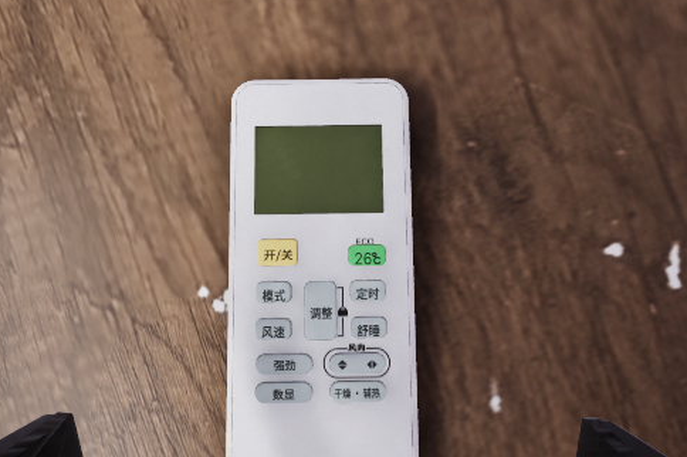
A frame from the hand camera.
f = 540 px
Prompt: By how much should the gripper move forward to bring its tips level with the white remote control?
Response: 2.2 inches

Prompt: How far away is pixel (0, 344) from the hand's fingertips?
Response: 4.9 inches

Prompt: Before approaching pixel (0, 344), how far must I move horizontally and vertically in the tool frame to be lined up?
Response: 4.2 inches left, then 0.8 inches down

